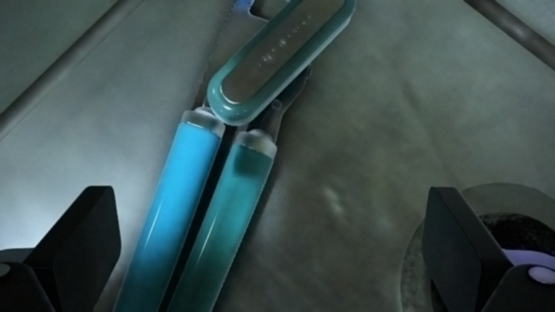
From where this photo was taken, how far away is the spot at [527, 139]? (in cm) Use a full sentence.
The spot at [527, 139] is at a depth of 26.5 cm.
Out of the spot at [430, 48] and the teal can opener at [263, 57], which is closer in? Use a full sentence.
Out of the spot at [430, 48] and the teal can opener at [263, 57], closest to the camera is the teal can opener at [263, 57].
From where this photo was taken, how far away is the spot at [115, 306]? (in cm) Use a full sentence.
The spot at [115, 306] is at a depth of 22.7 cm.
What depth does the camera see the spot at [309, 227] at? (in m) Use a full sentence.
In camera coordinates, the spot at [309, 227] has a depth of 0.256 m.
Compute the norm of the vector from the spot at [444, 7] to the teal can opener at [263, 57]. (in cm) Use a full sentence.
A string stretched from the spot at [444, 7] to the teal can opener at [263, 57] would measure 12.5 cm.
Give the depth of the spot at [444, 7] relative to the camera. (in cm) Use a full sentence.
The distance from the camera to the spot at [444, 7] is 27.6 cm.
